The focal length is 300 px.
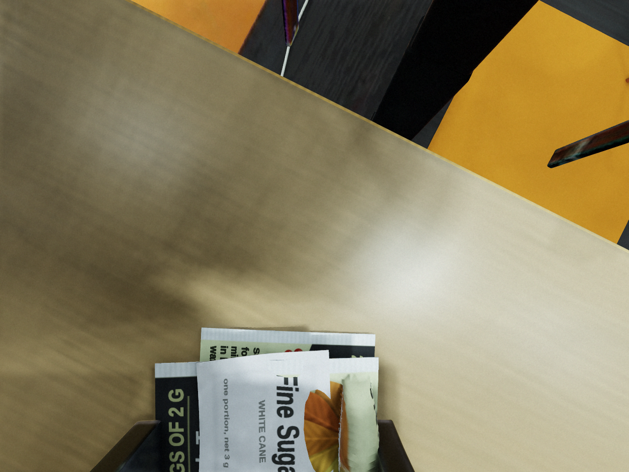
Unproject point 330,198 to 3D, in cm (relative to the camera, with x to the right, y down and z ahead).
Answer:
(0.6, -1.4, 10.8)

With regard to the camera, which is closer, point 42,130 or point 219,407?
point 219,407

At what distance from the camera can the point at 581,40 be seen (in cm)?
86.2

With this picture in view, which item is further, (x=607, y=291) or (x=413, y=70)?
(x=413, y=70)

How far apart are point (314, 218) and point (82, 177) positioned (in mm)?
86

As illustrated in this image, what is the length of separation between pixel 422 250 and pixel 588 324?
0.065 meters

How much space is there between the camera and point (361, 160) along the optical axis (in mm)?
108

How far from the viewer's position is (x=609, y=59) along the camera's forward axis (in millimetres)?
862

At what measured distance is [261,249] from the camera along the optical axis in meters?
0.107

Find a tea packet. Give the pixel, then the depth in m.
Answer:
(328,425), 0.085 m

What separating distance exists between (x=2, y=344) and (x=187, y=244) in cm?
7.5

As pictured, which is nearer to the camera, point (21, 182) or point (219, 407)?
point (219, 407)

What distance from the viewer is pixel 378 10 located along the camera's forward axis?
85.9 cm

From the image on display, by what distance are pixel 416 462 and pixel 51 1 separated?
21.4 cm

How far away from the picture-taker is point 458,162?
0.853 meters

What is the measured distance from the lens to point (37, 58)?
108 mm

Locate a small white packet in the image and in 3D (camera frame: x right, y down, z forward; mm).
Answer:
[242,397], at (-21, 46, 84)

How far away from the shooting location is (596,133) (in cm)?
18.8

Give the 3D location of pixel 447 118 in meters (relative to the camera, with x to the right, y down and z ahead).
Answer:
(0.384, -0.338, 0.855)
